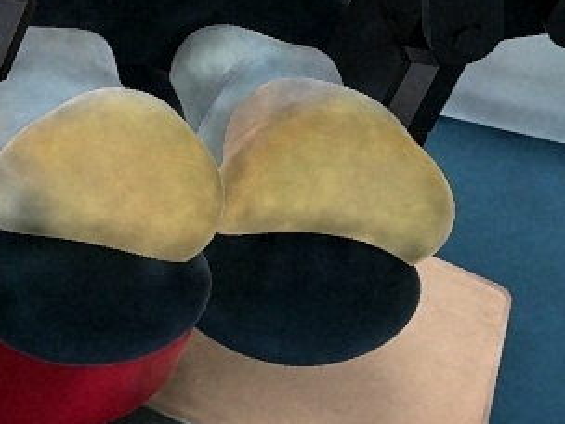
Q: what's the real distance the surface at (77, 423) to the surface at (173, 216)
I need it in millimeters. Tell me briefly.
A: Around 95 millimeters, point to point.
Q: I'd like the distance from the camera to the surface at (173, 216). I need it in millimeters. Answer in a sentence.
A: Its depth is about 417 millimeters.
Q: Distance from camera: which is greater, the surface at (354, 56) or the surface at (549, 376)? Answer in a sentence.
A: The farther one is the surface at (549, 376).
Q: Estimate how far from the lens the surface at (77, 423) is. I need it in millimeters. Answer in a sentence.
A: It's roughly 503 millimeters from the lens.
